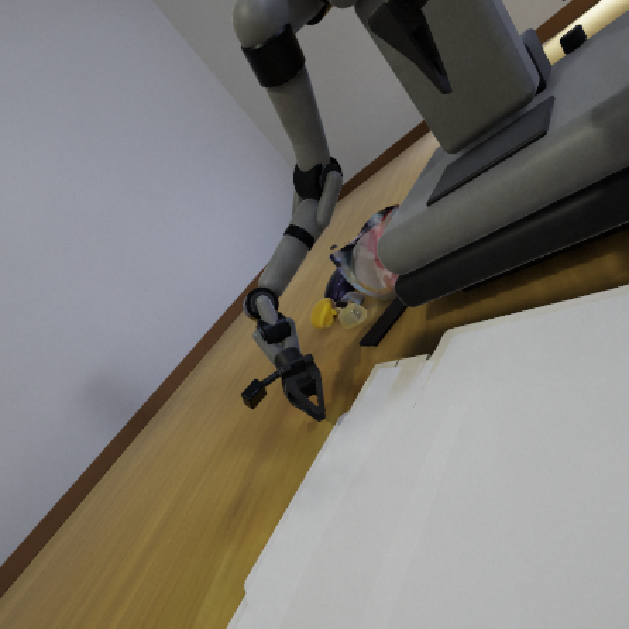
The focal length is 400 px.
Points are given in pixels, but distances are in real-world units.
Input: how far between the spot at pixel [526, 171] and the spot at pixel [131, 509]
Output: Looks like 139.3 cm.
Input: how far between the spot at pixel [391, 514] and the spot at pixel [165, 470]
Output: Looks like 106.5 cm.
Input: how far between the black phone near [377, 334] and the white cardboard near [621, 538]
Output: Looks like 65.3 cm.
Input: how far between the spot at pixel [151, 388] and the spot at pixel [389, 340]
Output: Looks like 175.4 cm.
